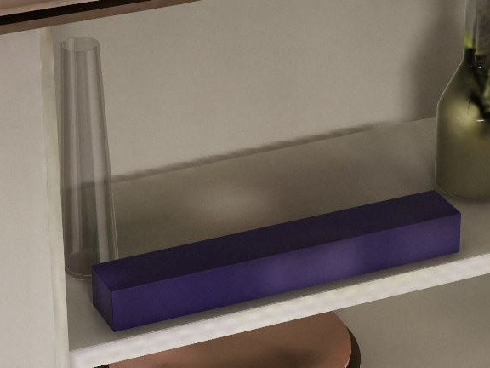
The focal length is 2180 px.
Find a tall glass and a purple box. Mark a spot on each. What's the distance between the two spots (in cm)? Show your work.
Tall glass: at (95, 184), depth ≈ 162.7 cm
Purple box: at (134, 302), depth ≈ 158.9 cm
Offset across the image ≈ 9.2 cm
Depth offset = 162.7 − 158.9 = 3.8 cm
Total distance = √(offset across the image² + depth offset²) = √(9.2² + 3.8²) = 10.0 cm
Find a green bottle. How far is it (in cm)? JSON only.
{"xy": [485, 100], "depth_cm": 173.5}
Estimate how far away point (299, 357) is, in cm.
179.4
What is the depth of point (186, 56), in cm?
178.3
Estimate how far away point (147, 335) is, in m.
1.593
